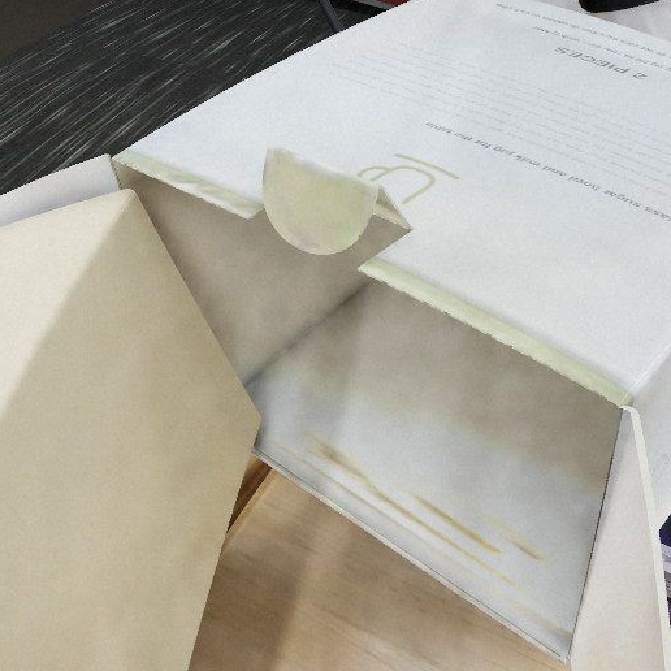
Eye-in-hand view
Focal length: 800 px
viewer distance to the white box at <393, 291> (inches): 13
foreground pick, the spot at <666, 290> vs the spot at <494, 85>: spot at <666, 290>
the spot at <403, 56> depth estimate (inches): 10
the spot at <659, 581> z distance from camera (inches): 4
camera-to-spot at <468, 53> distance (inches): 10
3D dist the white box at <393, 291> to the spot at <666, 290> (inches): 7
the spot at <195, 626> z-depth (inches): 9
camera range to the spot at <520, 620> (inches): 9
